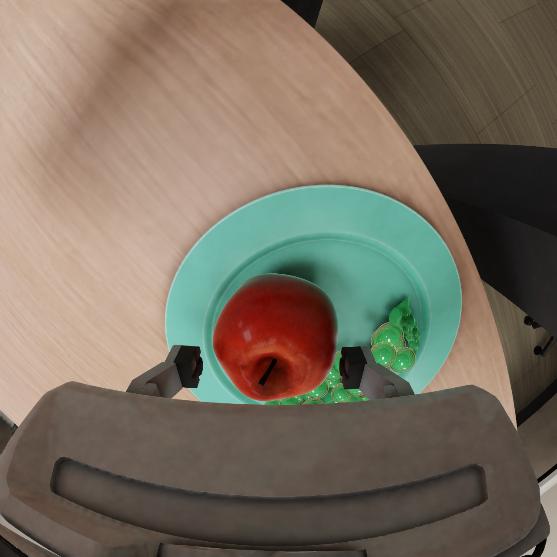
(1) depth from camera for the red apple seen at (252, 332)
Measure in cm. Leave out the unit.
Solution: 11.9
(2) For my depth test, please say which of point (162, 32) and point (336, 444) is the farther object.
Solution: point (162, 32)
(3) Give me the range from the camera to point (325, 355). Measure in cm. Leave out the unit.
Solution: 12.7
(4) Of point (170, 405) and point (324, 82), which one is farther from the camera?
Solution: point (324, 82)
